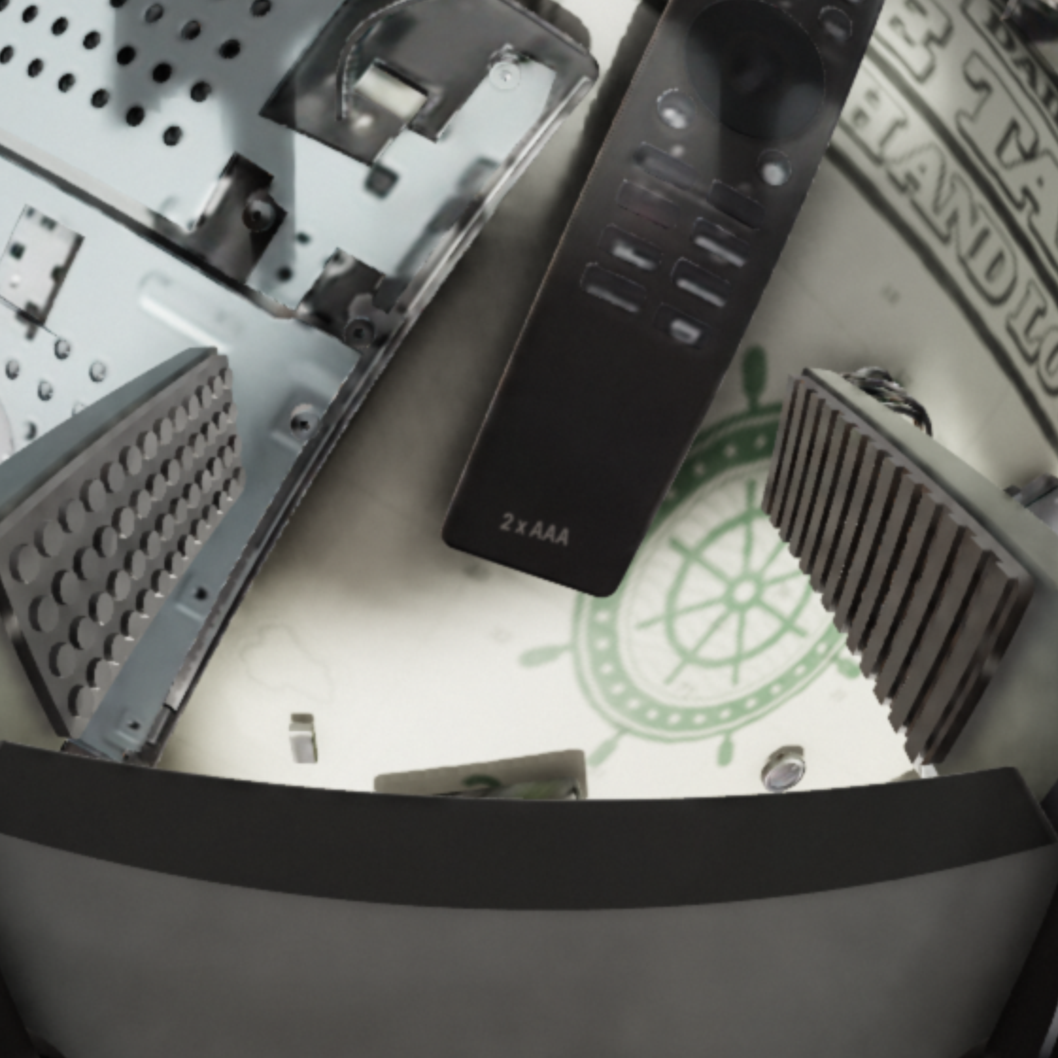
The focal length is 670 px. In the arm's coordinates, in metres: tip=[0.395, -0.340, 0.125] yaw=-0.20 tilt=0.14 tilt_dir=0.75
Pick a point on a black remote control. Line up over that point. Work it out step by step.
Black remote control: pixel (696, 108)
Spot straight below the gripper: (491, 357)
Offset right in the image ≈ 0.036 m
Offset up in the image ≈ 0.056 m
Image right, in the arm's axes = (cos(yaw), sin(yaw)) = (cos(-0.20), sin(-0.20)) = (0.980, -0.199)
Image up, in the arm's axes = (-sin(yaw), cos(yaw)) = (0.199, 0.980)
Move = offset right × image right + offset up × image up = 0.036 × (0.980, -0.199) + 0.056 × (0.199, 0.980) = (0.046, 0.048) m
Target = tip + move = (0.395, -0.340) + (0.046, 0.048) = (0.441, -0.292) m
Length of the move = √(0.046² + 0.048²) = 0.066 m
Lined up before the move (within 0.02 m)? 0.066 ≥ 0.02, so no
